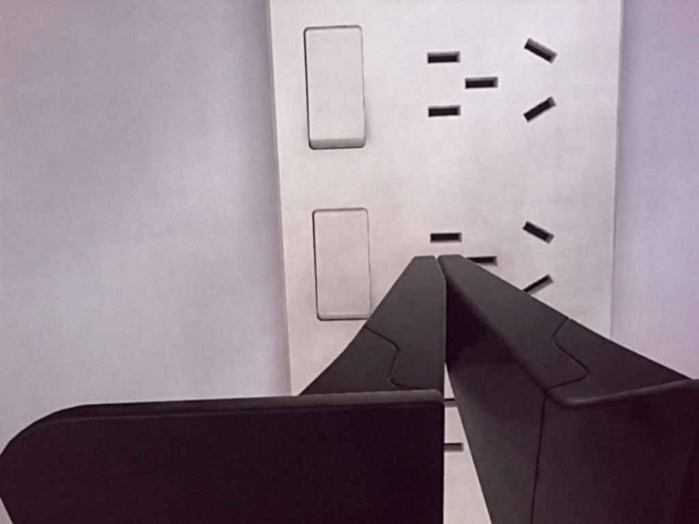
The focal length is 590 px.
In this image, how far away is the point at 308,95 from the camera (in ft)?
0.474

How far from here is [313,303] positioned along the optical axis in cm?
15.4

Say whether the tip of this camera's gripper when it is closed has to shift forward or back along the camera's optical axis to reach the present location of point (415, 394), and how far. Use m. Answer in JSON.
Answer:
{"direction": "back", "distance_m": 0.074}

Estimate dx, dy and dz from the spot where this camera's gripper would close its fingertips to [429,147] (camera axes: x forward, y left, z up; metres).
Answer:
(0.037, -0.004, 0.033)

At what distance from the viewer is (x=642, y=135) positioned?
6.71 inches

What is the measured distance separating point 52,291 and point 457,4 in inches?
5.68

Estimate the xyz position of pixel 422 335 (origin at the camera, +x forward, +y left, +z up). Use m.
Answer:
(0.072, -0.009, -0.009)

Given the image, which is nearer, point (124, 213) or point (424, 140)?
point (424, 140)

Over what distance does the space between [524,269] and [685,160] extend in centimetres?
6.5

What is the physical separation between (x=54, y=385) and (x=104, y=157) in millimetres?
75

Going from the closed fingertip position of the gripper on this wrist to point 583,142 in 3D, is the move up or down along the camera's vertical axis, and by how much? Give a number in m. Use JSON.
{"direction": "up", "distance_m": 0.033}

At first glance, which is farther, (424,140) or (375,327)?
(424,140)

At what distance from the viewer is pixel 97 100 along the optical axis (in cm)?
17.3

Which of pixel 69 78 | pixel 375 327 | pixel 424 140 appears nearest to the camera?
pixel 375 327

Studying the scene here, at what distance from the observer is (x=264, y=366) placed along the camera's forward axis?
184 millimetres

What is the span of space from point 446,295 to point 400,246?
0.188 ft

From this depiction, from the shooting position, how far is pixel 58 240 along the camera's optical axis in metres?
0.180

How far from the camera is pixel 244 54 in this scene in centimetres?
17.0

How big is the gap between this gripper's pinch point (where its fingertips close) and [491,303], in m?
0.030

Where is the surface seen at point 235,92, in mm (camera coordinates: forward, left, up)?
(172, 33, 50)

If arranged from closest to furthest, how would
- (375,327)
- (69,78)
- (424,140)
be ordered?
(375,327) → (424,140) → (69,78)

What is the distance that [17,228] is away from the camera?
7.07 inches

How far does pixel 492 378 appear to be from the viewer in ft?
0.245

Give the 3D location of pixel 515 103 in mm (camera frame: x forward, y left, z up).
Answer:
(145, -41, 39)

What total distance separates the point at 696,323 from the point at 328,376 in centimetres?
15.8

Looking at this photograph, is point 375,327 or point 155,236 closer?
point 375,327

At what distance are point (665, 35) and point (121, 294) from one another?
17.7 centimetres
